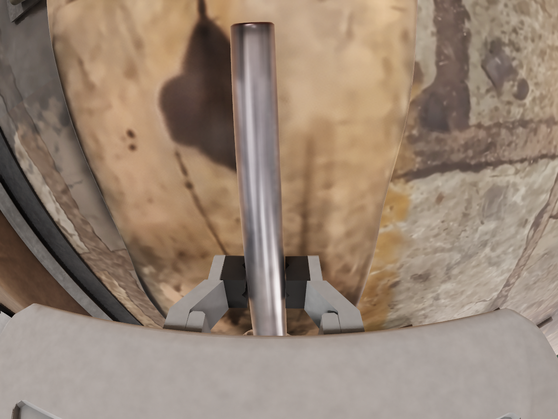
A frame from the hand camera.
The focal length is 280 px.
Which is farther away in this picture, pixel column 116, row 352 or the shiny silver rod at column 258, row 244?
Looks like the shiny silver rod at column 258, row 244.
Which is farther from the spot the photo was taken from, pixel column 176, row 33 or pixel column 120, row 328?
Pixel column 176, row 33, by depth.
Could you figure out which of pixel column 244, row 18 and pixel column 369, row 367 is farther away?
I'd go with pixel column 244, row 18.
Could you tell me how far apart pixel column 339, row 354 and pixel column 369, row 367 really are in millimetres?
That's roughly 9 millimeters.
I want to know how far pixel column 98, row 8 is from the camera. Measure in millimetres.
81 millimeters or so.
